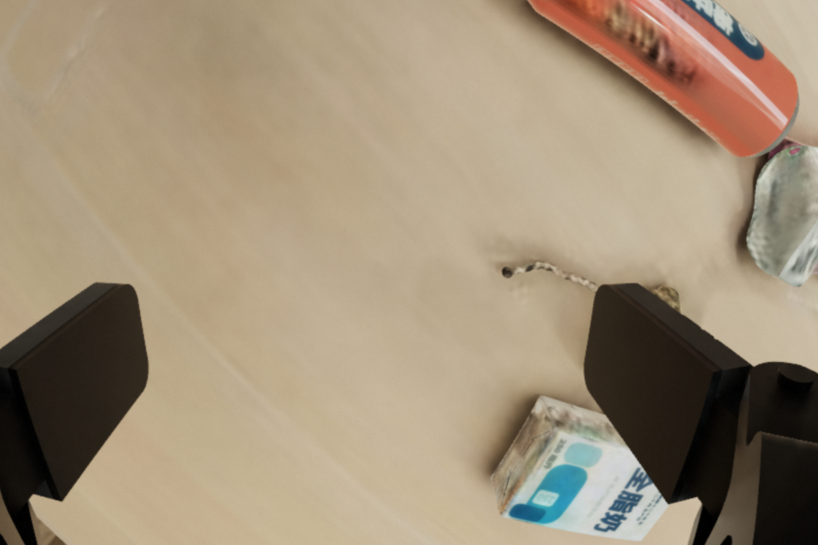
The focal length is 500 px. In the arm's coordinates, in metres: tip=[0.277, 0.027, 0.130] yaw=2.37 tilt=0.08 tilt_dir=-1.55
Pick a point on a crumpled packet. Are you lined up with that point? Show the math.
Crumpled packet: at (800, 197)
Spot straight below the gripper: (385, 208)
Gap right in the picture ≈ 0.234 m
Gap up in the picture ≈ 0.014 m
Picture right, in the arm's axes = (cos(yaw), sin(yaw)) = (cos(2.37), sin(2.37)) = (-0.717, 0.697)
Picture up, in the arm's axes = (-sin(yaw), cos(yaw)) = (-0.697, -0.717)
Move = gap right * picture right + gap up * picture up = 0.234 * (-0.717, 0.697) + 0.014 * (-0.697, -0.717) = (-0.178, 0.153) m
Target = tip + move = (0.277, 0.027) + (-0.178, 0.153) = (0.099, 0.180) m
Distance to move = sqrt((-0.178)^2 + 0.153^2) = 0.235 m
Lined up (within 0.02 m)? 0.235 >= 0.02, so no
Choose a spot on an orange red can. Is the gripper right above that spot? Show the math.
Orange red can: at (669, 16)
Spot straight below the gripper: (385, 208)
Gap right in the picture ≈ 0.121 m
Gap up in the picture ≈ 0.092 m
Picture right, in the arm's axes = (cos(yaw), sin(yaw)) = (cos(2.37), sin(2.37)) = (-0.717, 0.697)
Picture up, in the arm's axes = (-sin(yaw), cos(yaw)) = (-0.697, -0.717)
Move = gap right * picture right + gap up * picture up = 0.121 * (-0.717, 0.697) + 0.092 * (-0.697, -0.717) = (-0.151, 0.018) m
Target = tip + move = (0.277, 0.027) + (-0.151, 0.018) = (0.126, 0.045) m
Distance to move = sqrt((-0.151)^2 + 0.018^2) = 0.152 m
Lined up (within 0.02 m)? 0.152 >= 0.02, so no
